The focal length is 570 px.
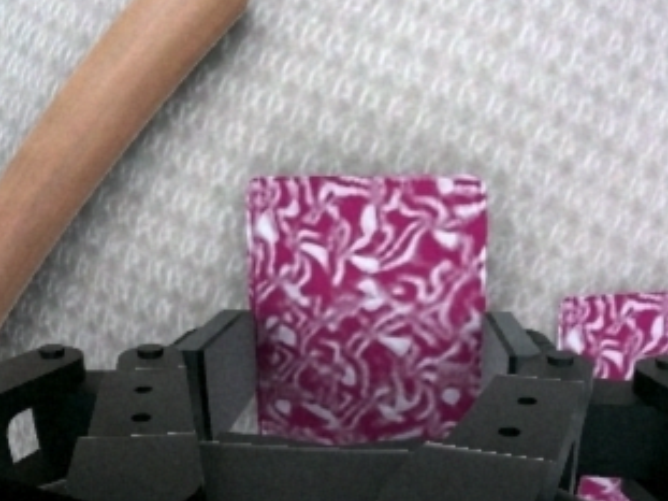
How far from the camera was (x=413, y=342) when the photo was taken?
137mm

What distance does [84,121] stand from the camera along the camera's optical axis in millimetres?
135

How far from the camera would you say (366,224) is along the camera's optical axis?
0.134 meters

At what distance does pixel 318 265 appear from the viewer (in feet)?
0.453

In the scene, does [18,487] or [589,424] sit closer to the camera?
[18,487]

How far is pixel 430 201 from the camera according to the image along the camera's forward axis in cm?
13.0

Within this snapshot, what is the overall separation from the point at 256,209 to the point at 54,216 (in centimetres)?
6.0

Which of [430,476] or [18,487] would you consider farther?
[430,476]

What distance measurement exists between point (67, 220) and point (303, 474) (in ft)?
0.397

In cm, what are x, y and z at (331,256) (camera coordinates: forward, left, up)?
(13.7, 0.1, -0.2)

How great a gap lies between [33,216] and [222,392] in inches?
2.97

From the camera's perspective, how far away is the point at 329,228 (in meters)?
0.136

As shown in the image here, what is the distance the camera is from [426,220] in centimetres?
13.1

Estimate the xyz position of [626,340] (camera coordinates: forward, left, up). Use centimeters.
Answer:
(14.5, -8.2, -2.7)

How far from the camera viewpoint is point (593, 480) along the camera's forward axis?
0.152m

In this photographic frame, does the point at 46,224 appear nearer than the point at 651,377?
No

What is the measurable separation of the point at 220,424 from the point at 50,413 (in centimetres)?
3.6
